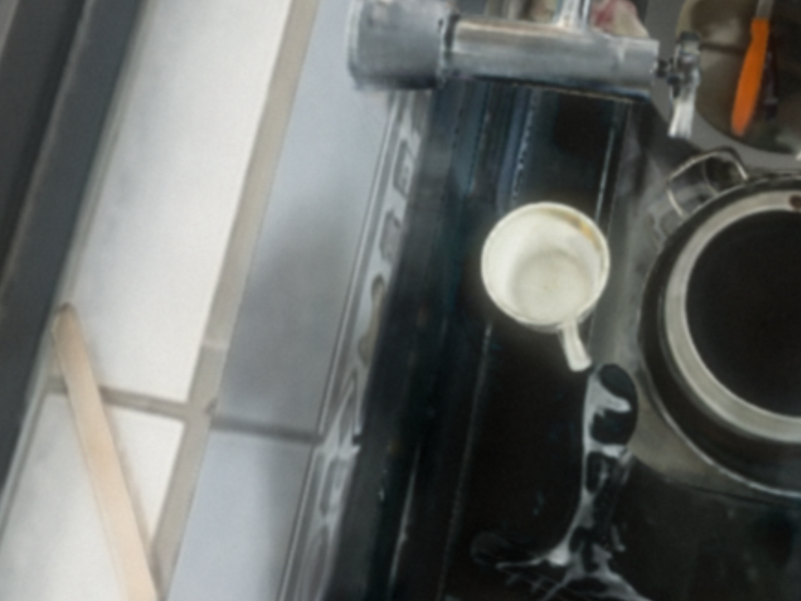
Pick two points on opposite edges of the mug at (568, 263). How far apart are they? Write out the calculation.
Physical size ~ 7.1 cm
Edges: (520, 322), (598, 228)
Size in the image = sqrt((598 - 520)**2 + (322 - 228)**2) = 122 px
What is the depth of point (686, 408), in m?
0.669
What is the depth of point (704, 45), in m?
0.801
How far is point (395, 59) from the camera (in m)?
0.410
